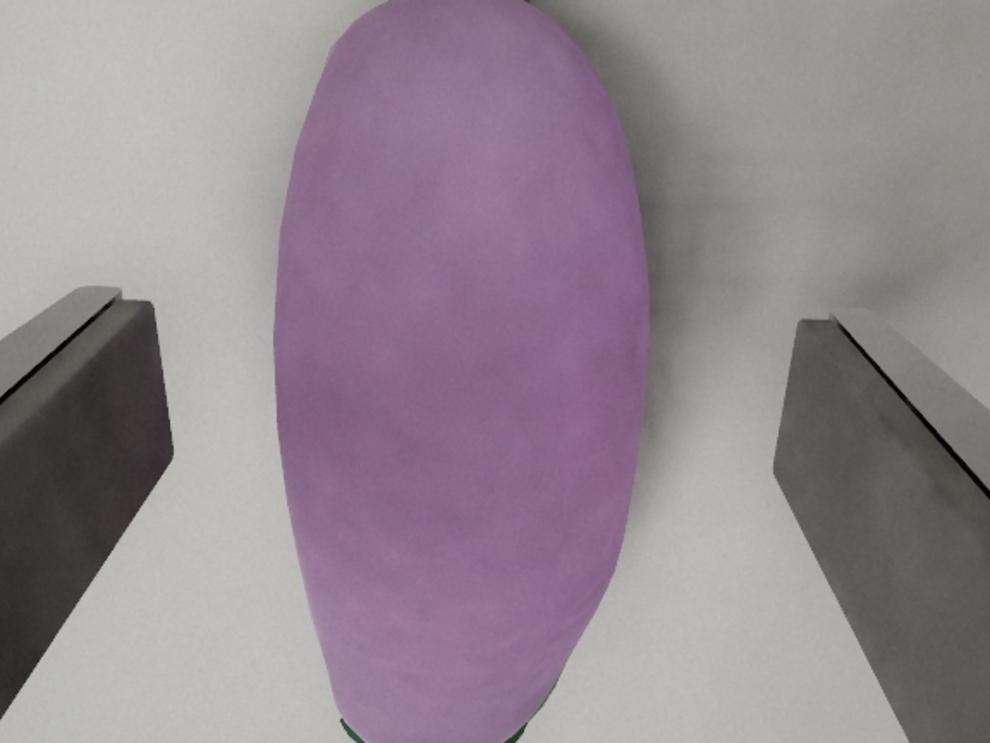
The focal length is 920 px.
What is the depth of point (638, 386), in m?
0.088
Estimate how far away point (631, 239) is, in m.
0.084
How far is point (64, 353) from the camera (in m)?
0.075
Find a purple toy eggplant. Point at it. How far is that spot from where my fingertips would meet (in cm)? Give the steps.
Where the fingertips would meet: pixel (476, 388), depth ≈ 9.2 cm
Purple toy eggplant: pixel (471, 260), depth ≈ 7.4 cm
Ahead = object depth − fingertip depth = 7.4 − 9.2 = -1.8 cm
Right of the fingertips ≈ 0.0 cm
Down from the fingertips ≈ -1.1 cm
Distance = √(ahead² + right² + down²) = √((-1.8)² + 0.0² + (-1.1)²) = 2.1 cm
